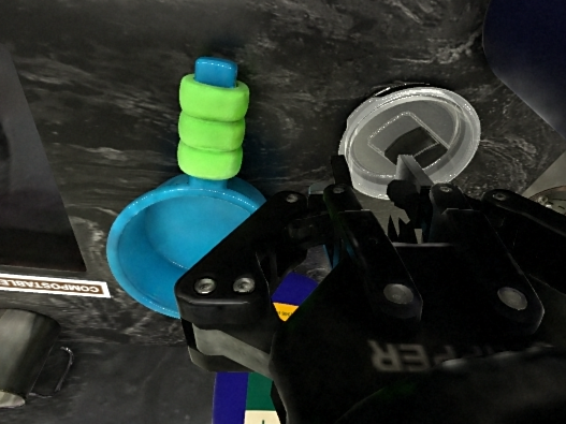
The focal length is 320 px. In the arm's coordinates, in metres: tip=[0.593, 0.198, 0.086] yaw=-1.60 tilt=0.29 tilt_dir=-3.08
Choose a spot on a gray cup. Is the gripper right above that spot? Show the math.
Gray cup: pixel (11, 347)
Going straight down, the gripper lands at: (357, 128)
Error right in the picture: about -0.347 m
Error up in the picture: about -0.246 m
Picture right, in the arm's axes = (cos(yaw), sin(yaw)) = (cos(-1.60), sin(-1.60)) = (-0.029, -1.000)
Picture up, in the arm's axes = (-sin(yaw), cos(yaw)) = (1.000, -0.029)
Move = error right * picture right + error up * picture up = -0.347 * (-0.029, -1.000) + (-0.246) * (1.000, -0.029) = (-0.236, 0.354) m
Goal = tip + move = (0.593, 0.198) + (-0.236, 0.354) = (0.357, 0.552) m
Length of the move = sqrt((-0.236)^2 + 0.354^2) = 0.425 m
Lined up (within 0.02 m)? 0.425 >= 0.02, so no
